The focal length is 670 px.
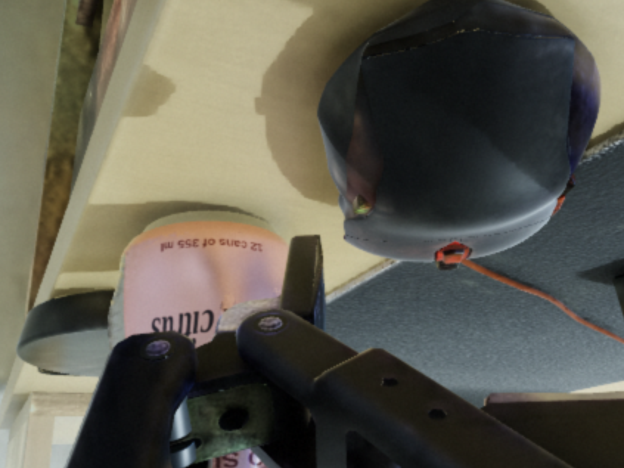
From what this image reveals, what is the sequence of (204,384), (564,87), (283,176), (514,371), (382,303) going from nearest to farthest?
(204,384) < (564,87) < (283,176) < (382,303) < (514,371)

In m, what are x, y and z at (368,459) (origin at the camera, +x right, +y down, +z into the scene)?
(0.008, 0.034, 0.100)

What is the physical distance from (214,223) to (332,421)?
0.468 feet

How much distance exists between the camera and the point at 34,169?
35.38 inches

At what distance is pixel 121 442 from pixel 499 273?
246 millimetres

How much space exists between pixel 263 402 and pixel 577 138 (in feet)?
0.306

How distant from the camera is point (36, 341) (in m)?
0.320

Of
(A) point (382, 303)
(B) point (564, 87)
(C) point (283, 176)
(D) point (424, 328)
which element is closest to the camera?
(B) point (564, 87)

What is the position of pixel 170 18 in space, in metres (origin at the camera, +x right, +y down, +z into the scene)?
(-0.031, -0.047, 0.148)

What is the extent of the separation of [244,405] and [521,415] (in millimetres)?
46

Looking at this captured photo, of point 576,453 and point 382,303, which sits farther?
point 382,303

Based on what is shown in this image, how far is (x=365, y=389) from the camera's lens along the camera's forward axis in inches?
3.60

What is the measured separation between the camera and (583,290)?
1.107 ft

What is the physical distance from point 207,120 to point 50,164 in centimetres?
61.7

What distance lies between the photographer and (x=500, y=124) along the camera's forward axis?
5.59 inches

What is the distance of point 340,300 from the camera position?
0.339m

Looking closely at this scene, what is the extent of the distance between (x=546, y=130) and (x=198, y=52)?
0.082 m

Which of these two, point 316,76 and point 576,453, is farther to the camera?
point 316,76

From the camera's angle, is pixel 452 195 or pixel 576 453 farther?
pixel 452 195

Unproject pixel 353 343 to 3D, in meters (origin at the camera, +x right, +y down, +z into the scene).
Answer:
(0.027, 0.070, 0.425)

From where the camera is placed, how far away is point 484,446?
8.0 centimetres

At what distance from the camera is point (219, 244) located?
0.227m

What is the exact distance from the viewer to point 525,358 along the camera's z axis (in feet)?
1.630
